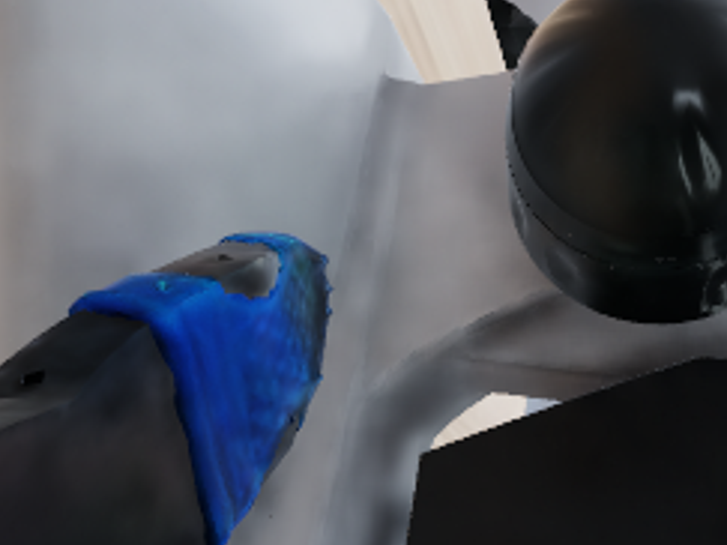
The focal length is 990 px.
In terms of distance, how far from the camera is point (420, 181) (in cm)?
21.4

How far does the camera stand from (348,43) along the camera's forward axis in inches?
8.32

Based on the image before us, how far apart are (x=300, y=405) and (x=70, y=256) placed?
69 millimetres

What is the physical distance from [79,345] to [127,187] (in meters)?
0.09

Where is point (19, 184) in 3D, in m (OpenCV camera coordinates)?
(-0.050, -0.013, 0.162)

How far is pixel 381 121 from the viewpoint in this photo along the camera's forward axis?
21.8cm

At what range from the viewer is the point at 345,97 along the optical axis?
0.690ft

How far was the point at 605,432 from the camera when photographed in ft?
0.60

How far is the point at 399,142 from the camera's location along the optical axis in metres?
0.22

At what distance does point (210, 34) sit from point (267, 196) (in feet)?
0.10

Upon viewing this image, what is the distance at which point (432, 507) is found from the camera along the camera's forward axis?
193 millimetres

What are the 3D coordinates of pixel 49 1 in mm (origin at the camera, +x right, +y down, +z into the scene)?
(-44, -40, 158)

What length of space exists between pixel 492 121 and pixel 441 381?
0.06 metres

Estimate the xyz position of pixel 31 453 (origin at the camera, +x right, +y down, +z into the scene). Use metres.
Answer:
(-0.024, 0.014, 0.081)

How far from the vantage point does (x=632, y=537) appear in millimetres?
177

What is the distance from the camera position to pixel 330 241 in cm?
20.6

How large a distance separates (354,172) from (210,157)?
0.126 feet

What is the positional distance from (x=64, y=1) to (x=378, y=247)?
7.7cm
